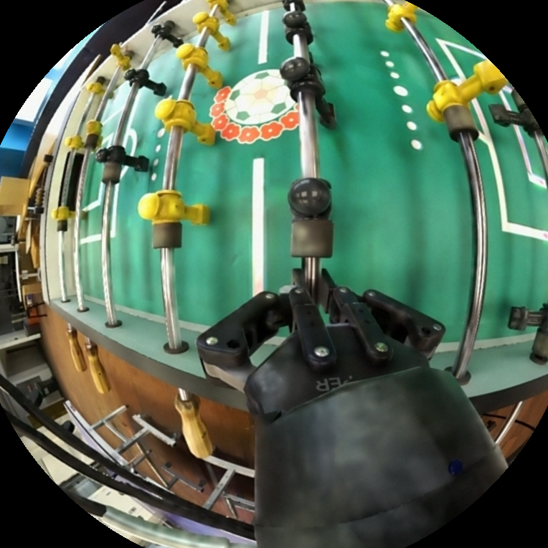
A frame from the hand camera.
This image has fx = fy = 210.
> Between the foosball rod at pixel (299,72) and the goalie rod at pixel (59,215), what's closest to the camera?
foosball rod
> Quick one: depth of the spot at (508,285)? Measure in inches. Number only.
5.9
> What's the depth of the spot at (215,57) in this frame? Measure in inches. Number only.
9.4
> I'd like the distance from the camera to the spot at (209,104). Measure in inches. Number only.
10.0
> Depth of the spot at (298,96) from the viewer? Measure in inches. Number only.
5.6
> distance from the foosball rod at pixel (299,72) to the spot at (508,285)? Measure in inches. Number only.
13.7
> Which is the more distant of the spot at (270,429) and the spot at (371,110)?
spot at (371,110)
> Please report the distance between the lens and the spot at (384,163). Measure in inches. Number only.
7.7
